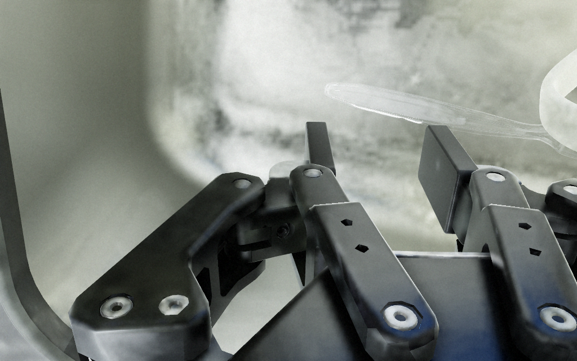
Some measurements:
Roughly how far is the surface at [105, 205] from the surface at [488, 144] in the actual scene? 191 mm.
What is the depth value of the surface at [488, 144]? 255 mm.
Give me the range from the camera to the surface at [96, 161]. 191 mm.
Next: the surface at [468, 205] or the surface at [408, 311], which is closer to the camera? The surface at [408, 311].
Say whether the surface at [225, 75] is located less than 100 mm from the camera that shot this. No.
